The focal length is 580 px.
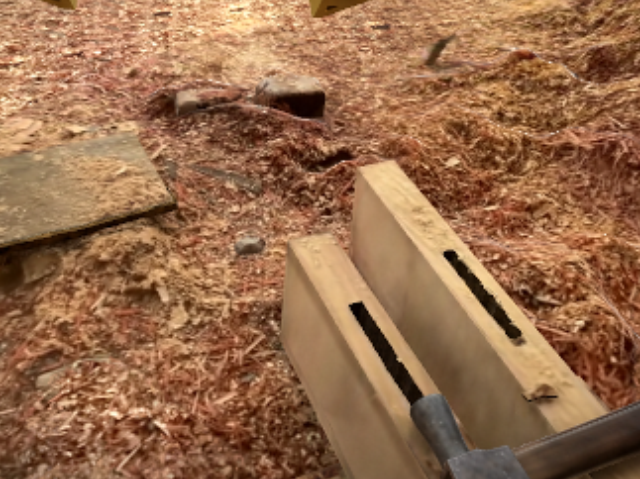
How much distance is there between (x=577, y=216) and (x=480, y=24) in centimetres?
65.2

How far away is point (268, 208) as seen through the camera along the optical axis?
851mm

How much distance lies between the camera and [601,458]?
15.07 inches

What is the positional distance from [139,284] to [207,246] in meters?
0.12

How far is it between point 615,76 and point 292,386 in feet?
2.85

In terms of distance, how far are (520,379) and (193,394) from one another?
34.0cm

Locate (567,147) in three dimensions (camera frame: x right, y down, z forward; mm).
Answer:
(400, -150, 943)

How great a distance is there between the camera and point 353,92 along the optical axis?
1.11 m

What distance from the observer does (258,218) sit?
2.755 feet

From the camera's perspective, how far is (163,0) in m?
1.32

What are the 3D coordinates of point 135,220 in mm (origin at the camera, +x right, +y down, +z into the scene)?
(-239, -25, 743)

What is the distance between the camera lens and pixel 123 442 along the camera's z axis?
0.58 metres

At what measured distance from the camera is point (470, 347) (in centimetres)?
50.1

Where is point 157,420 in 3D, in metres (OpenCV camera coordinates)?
(-0.167, 0.185, 0.596)

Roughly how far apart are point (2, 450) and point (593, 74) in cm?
111.4

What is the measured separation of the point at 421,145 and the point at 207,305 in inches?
17.76

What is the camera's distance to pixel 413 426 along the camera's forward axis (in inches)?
16.22

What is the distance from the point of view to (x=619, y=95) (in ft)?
3.21
